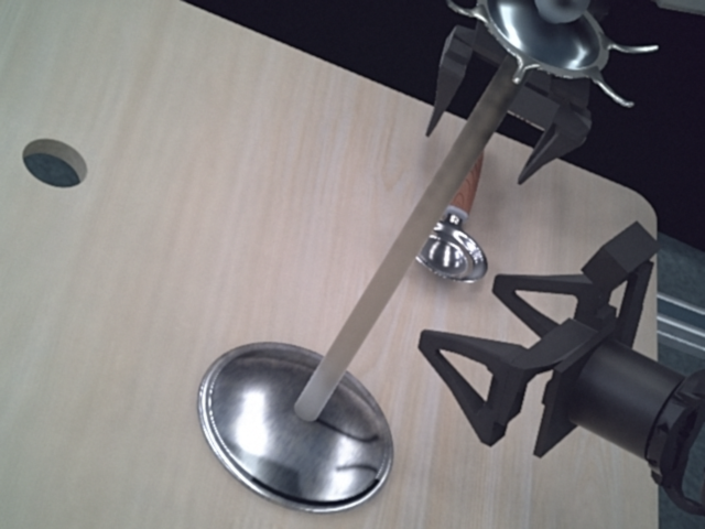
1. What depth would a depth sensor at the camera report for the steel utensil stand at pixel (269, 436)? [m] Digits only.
1.33
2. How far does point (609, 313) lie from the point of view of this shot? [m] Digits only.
1.23
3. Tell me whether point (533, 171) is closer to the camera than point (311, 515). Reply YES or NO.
NO.
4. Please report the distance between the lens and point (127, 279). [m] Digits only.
1.40
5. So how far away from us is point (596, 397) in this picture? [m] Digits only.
1.15
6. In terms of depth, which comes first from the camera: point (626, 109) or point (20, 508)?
point (20, 508)
